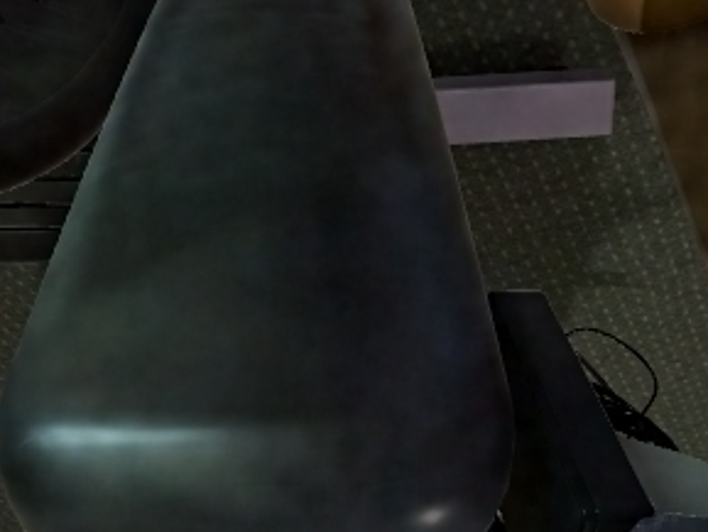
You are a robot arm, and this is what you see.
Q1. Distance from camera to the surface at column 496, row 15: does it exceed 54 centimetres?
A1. Yes.

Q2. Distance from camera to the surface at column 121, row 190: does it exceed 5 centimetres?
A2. Yes.

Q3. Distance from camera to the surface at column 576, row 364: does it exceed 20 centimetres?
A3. No.

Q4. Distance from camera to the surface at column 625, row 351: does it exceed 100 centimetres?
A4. Yes.

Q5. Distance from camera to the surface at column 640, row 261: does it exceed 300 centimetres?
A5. No.

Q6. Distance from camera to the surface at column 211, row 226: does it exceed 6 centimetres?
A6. Yes.

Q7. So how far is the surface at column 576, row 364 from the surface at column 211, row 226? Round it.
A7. Roughly 4 centimetres.

